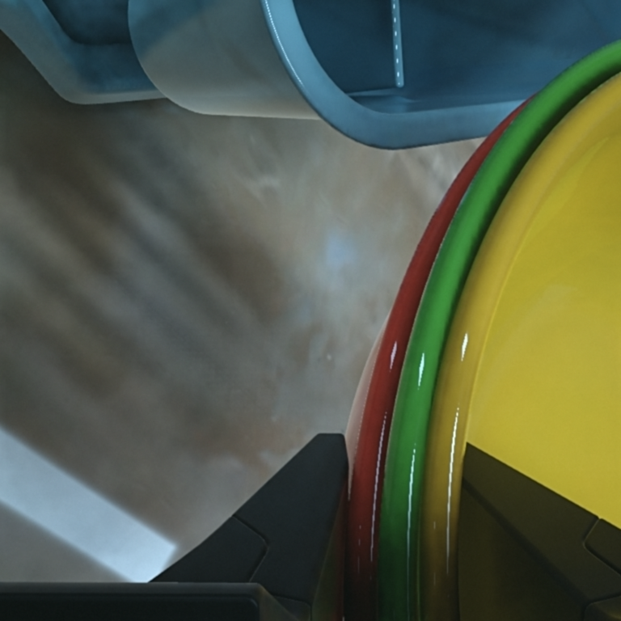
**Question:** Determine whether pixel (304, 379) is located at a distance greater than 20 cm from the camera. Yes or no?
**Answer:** Yes

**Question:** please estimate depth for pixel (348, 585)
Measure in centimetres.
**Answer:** ~8.7 cm

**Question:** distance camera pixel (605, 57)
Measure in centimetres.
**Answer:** ~10.6 cm

